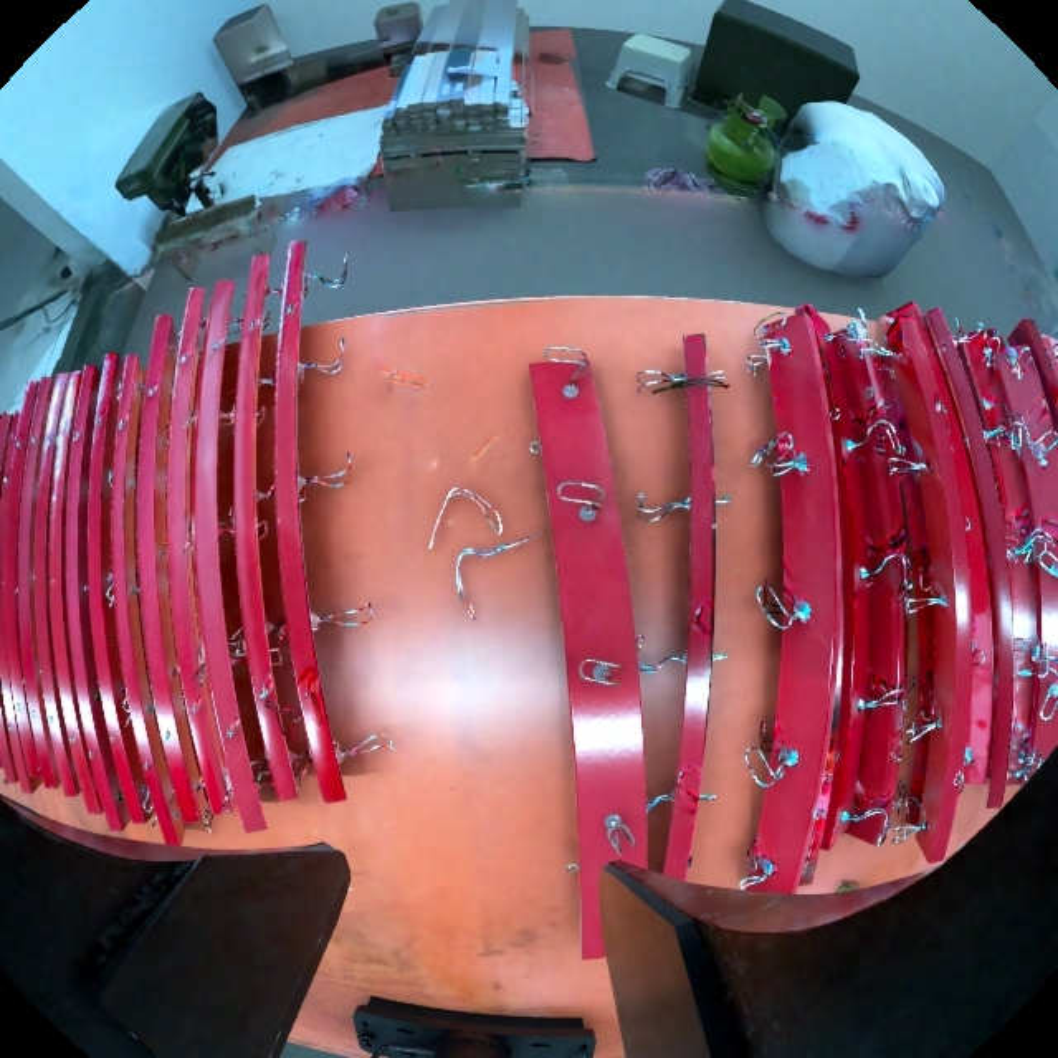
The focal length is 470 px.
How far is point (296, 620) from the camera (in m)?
0.253
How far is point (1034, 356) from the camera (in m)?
0.218
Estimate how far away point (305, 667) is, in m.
0.249
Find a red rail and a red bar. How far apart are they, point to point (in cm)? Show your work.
Red rail: pixel (820, 665), depth ≈ 23.9 cm
Red bar: pixel (602, 622), depth ≈ 26.7 cm
Offset across the image ≈ 13.5 cm
Depth offset = 26.7 − 23.9 = 2.8 cm
Distance = √(offset across the image² + depth offset²) = √(13.5² + 2.8²) = 13.8 cm
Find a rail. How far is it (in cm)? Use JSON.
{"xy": [232, 764], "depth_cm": 23.0}
